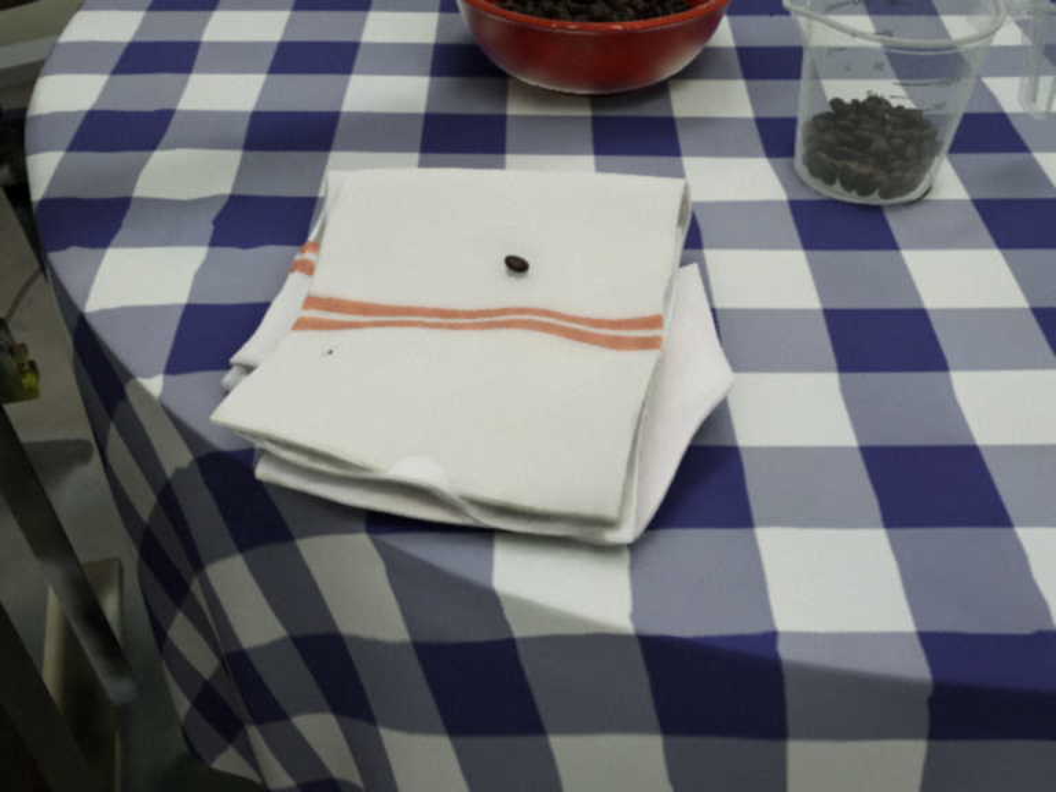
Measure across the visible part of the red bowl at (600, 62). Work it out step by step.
True size ~ 11.4 cm
Edges: (481, 48), (702, 48)
Apparent size = 702 - 481 = 221 px
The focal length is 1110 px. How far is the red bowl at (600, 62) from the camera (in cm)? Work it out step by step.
Distance from the camera = focal length * true size / apparent size = 1110 * 11.4 / 221 = 57.3 cm
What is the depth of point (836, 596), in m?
0.351
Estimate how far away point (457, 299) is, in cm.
42.7
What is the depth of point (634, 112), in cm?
57.7
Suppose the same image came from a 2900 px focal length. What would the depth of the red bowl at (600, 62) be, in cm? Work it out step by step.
Distance from the camera = focal length * true size / apparent size = 2900 * 11.4 / 221 = 149.6 cm
